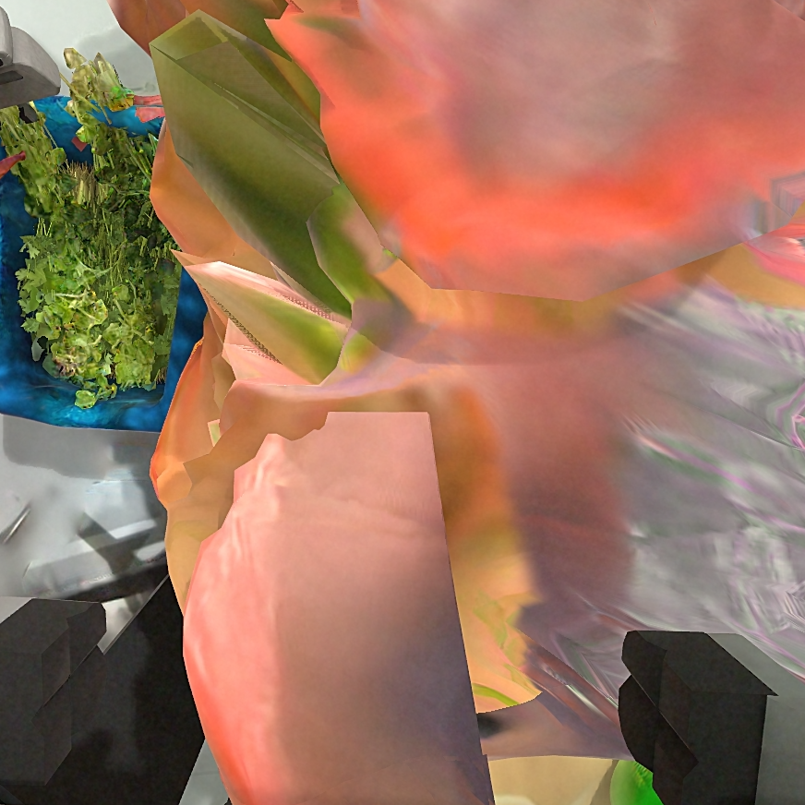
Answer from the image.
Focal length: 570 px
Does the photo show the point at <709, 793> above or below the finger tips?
In the photo, the point at <709, 793> is below the finger tips.
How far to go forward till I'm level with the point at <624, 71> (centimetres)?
Approx. 4.2 centimetres.
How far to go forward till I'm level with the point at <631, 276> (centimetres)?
Approx. 4.5 centimetres.
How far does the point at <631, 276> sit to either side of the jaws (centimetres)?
Maybe 5.8 centimetres to the right.
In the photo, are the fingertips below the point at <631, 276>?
Yes.
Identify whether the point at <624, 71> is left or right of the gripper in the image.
Right!
